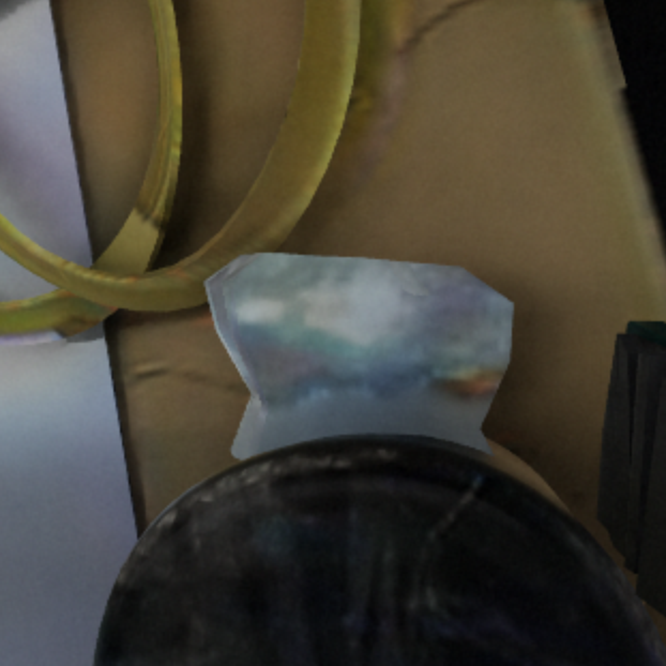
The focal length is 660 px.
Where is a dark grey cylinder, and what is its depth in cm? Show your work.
Position in the image: (326, 583)
Endpoints: (118, 576), (624, 576)
Span in the image = 624 - 118 = 506 px
Real span: about 8.6 cm
Distance = focal length * real span / span in the image = 660 * 8.6 / 506 = 11.2 cm
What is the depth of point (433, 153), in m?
0.177
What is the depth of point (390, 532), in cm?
10.9
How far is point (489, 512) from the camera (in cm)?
10.5
